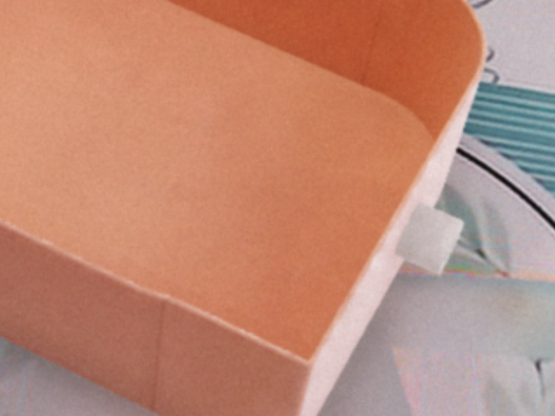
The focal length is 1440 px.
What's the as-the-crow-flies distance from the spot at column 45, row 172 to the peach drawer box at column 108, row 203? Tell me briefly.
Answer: The distance is about 2.0 centimeters.
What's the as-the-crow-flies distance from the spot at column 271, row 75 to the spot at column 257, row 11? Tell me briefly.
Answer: The distance is about 2.0 centimeters.
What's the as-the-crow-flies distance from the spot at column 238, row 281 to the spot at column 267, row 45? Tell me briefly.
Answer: The distance is about 9.0 centimeters.
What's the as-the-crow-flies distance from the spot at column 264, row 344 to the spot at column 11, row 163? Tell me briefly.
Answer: The distance is about 12.1 centimeters.
